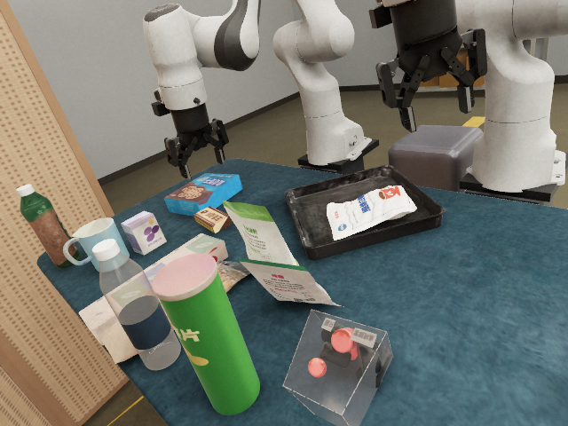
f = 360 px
what depth is the clear plastic box at [324, 364] at
Answer: about 0.410 m
How far apart are the green canister at [224, 366] and the clear plastic bottle at [153, 336] in real space, point to point?
Answer: about 0.152 m
Does the clear plastic bottle at [153, 336] sit beyond the 0.3 m mark from the camera? Answer yes or no.
Answer: yes
The white sugar bag at [342, 227] vs the green canister at [224, 366], which is nearer the lens?
Answer: the green canister
Who's farther from the camera here, the point at [464, 14] or the point at [313, 32]?
Answer: the point at [313, 32]
Let me know whether the drink bottle at [54, 229] is farther from the camera than 1.6 m. Answer yes or no.
Answer: no
Need depth of the point at [302, 43] from the camera.
Answer: about 0.939 m
Given the point at [382, 234] and the point at [303, 190], return the one closer to the camera.
Answer: the point at [382, 234]
